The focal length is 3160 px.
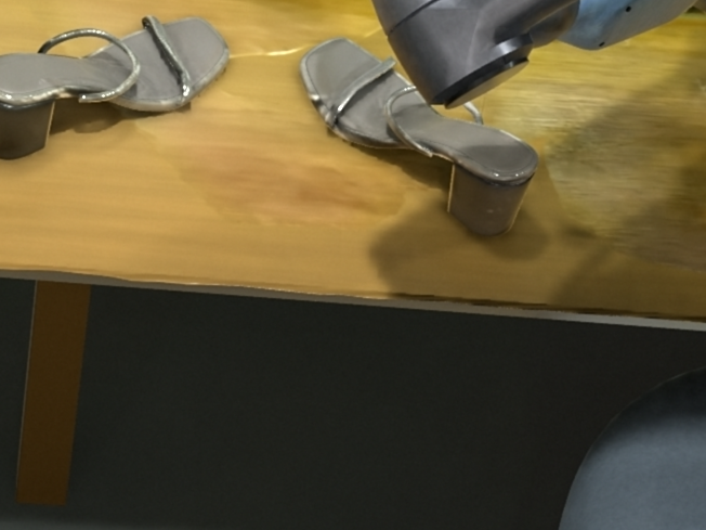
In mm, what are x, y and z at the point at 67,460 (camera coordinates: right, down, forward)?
(-251, 171, 2773)

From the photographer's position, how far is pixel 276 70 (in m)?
2.683

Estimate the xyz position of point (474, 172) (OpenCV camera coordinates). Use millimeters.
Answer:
(97, -73, 2523)

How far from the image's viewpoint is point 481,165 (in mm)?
2522

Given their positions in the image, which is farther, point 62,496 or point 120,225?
point 62,496

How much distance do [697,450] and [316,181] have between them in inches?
15.07

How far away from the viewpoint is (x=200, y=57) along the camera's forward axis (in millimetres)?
2662

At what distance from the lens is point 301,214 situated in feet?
8.392

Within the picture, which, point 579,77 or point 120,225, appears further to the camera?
point 579,77

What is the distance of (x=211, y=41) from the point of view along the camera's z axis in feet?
8.787

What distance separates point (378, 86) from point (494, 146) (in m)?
0.167

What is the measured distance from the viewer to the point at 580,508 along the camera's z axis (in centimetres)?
258.6

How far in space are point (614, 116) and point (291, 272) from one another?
1.181 feet

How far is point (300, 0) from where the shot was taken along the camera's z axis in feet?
9.041

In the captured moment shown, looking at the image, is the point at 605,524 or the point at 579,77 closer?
the point at 605,524

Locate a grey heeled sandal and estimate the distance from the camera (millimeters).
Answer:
(18,102), 2502 millimeters

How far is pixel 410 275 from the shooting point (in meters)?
2.524

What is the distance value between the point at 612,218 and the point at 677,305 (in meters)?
0.106
